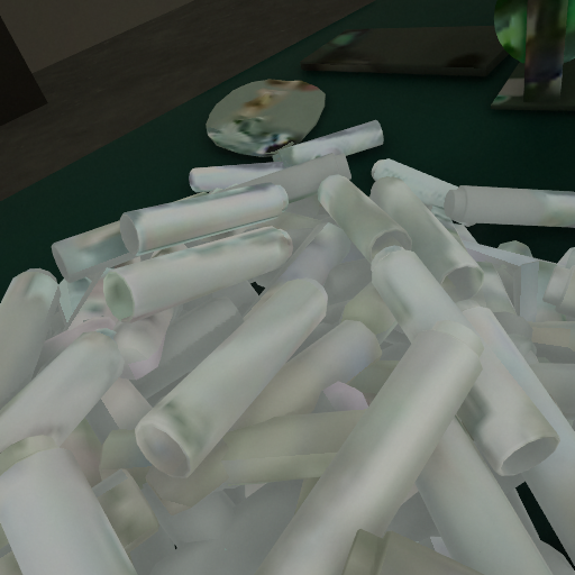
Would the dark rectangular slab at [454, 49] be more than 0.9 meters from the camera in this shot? No.
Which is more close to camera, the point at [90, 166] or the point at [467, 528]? The point at [467, 528].
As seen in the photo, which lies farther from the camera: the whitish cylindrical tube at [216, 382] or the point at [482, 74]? The point at [482, 74].
